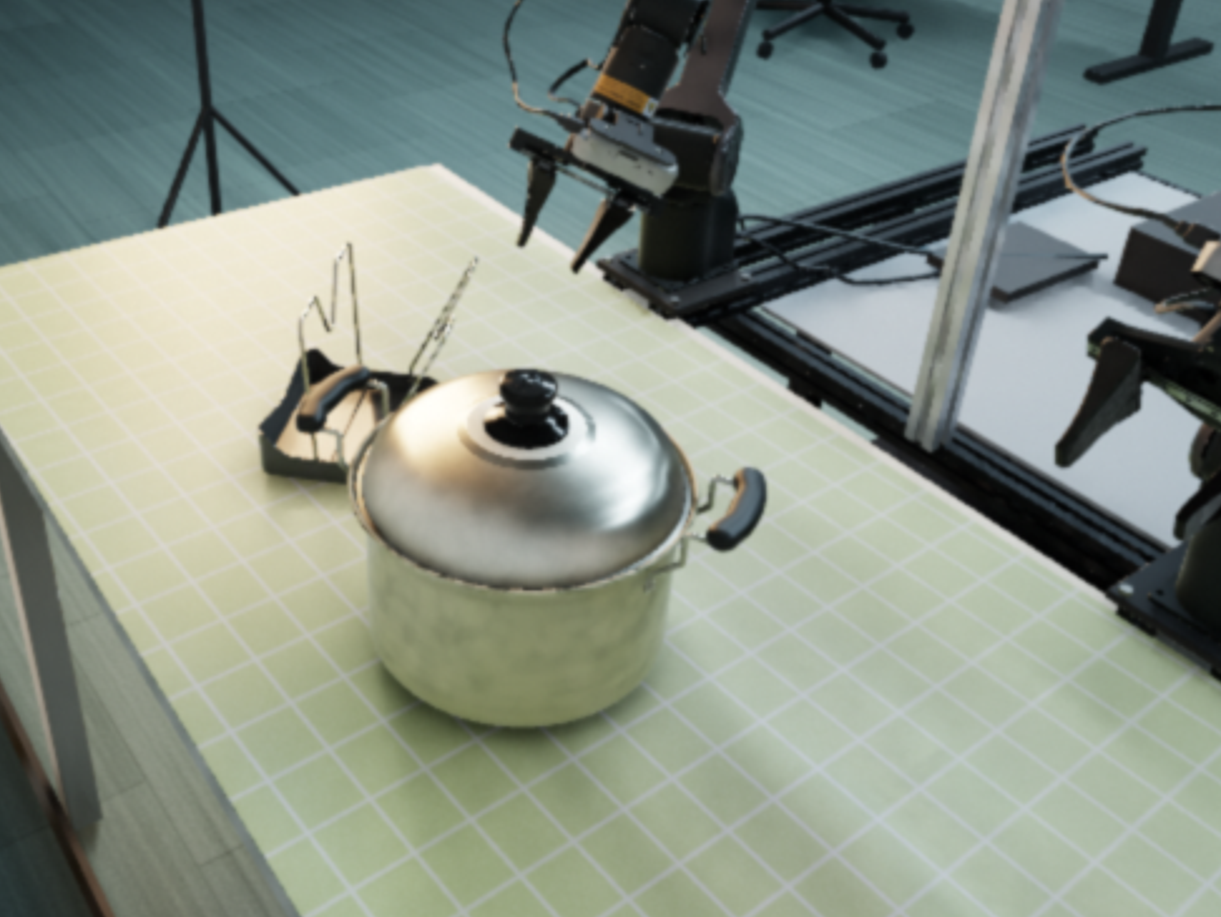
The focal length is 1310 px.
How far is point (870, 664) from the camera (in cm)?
89.4
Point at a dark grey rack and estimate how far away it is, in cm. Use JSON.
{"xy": [275, 435], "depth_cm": 107.7}
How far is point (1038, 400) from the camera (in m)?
1.217
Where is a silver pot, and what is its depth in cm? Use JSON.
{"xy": [579, 667], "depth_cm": 80.5}
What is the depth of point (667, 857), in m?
0.755
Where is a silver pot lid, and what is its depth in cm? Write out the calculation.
Pixel: (541, 483)
Endpoints: (356, 479), (687, 479)
Size in the image = 687 - 356 = 331 px
Physical size ≈ 20.8 cm
Distance = focal length · physical size / size in the image = 1310 · 20.8 / 331 = 82.3 cm
